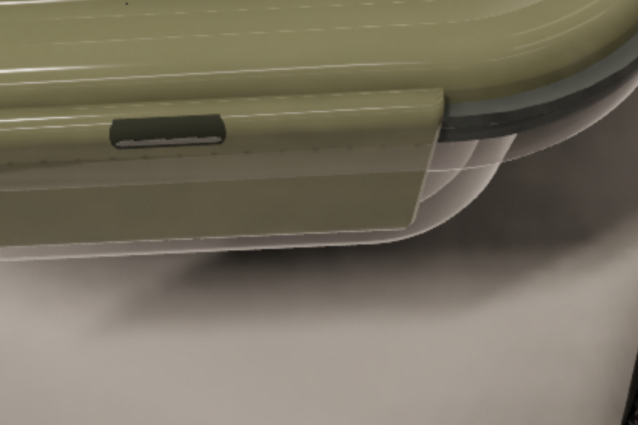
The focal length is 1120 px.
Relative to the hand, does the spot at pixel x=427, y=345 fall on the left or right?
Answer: To reach the spot at pixel x=427, y=345, the hand has to go right.
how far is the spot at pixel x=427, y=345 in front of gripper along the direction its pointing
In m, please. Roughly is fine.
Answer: Depth-wise, along the approach, the spot at pixel x=427, y=345 lies in front of the fingers by 0.01 meters.
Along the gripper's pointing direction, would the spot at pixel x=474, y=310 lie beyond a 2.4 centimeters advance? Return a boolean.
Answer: false
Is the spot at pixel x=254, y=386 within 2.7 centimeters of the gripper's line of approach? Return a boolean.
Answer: true
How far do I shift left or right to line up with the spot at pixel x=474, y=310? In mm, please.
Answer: Centering the tool tip on the spot at pixel x=474, y=310 calls for a sideways translation of 36 millimeters to the right.
